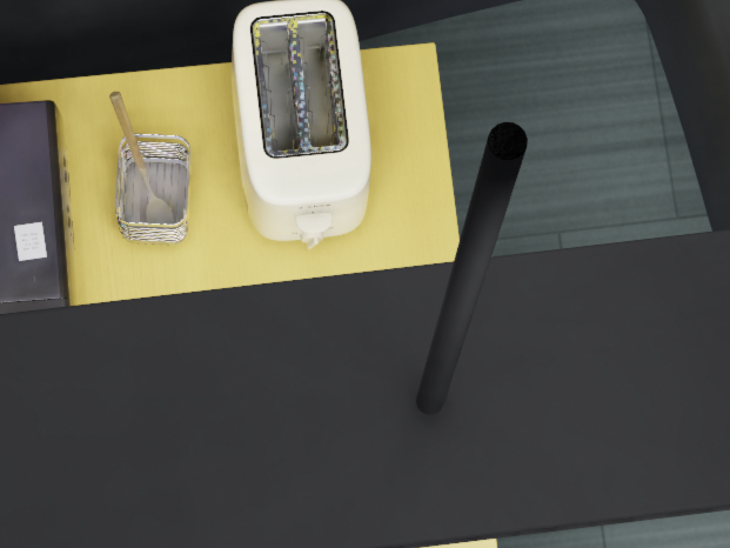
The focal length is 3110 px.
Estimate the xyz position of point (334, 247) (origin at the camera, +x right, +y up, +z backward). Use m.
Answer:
(-0.033, 0.029, -3.396)

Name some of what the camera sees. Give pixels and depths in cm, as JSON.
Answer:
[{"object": "white toaster", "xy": [309, 42], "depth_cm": 337.0}, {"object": "wooden handled utensil", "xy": [159, 212], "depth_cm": 336.9}]

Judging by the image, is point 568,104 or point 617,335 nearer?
point 617,335

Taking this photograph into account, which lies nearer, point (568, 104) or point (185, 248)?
point (185, 248)

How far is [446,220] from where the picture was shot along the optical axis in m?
3.408

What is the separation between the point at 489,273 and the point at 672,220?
96.02 inches

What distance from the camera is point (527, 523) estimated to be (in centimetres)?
174.9

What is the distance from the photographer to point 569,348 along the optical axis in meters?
1.774

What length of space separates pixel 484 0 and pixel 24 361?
8.255 feet

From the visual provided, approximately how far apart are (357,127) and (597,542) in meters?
1.024

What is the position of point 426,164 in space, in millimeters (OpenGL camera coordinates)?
(67, 121, -3422)

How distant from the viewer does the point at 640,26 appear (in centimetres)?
425.8

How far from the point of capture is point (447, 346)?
1584mm

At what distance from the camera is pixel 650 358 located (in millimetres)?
1774

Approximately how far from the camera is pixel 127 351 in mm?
1764

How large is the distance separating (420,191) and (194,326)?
1658 mm

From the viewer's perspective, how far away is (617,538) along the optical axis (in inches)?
161.08

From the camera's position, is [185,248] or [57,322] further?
[185,248]
